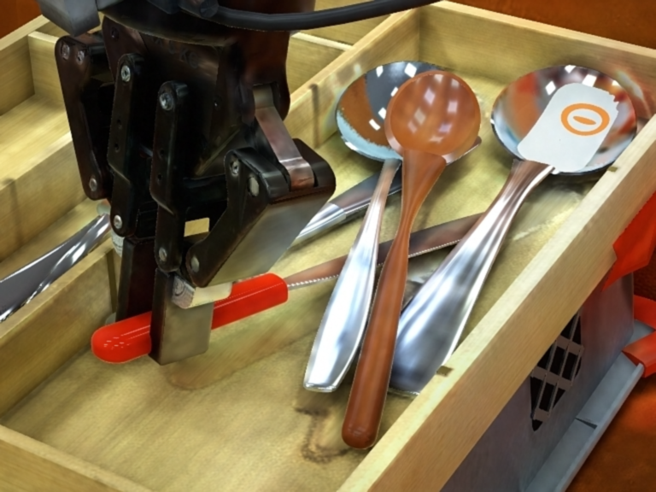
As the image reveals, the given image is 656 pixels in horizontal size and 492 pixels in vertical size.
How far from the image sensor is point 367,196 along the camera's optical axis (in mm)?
664

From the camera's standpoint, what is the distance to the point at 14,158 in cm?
70.2

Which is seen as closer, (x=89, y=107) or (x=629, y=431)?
(x=89, y=107)

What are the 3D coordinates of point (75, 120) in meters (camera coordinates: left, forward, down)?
(0.090, 0.553, -0.045)

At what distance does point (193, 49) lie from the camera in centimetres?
49.2

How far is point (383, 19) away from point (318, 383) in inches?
11.10

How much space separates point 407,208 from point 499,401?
0.335 feet

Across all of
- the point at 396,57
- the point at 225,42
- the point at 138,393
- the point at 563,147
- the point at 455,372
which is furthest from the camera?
the point at 396,57

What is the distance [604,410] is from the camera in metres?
0.72

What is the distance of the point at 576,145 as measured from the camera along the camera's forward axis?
703 millimetres

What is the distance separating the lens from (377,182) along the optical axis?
0.65 meters

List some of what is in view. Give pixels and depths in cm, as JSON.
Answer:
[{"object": "brown spoon", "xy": [449, 114], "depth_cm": 69.2}, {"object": "silver serving utensil", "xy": [333, 336], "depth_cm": 56.8}]

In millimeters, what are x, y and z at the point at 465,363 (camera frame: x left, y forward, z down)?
(-47, 524, 40)

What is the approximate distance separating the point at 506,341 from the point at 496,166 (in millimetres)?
160

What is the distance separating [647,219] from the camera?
2.198 ft

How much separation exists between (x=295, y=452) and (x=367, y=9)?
0.20 meters

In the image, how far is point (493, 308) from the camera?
549mm

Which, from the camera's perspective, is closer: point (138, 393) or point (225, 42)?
point (225, 42)
